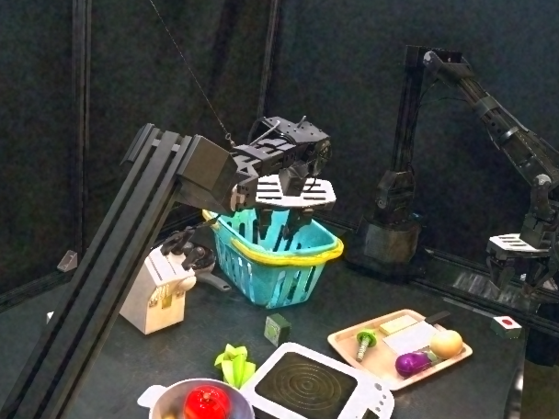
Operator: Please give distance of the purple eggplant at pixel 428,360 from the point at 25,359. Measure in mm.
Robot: Roughly 591 mm.
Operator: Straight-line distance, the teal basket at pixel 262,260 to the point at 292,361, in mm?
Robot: Roughly 170 mm.
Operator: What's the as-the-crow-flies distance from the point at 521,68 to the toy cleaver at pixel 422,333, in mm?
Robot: Roughly 589 mm.
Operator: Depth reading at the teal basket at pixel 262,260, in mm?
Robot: Roughly 867 mm.
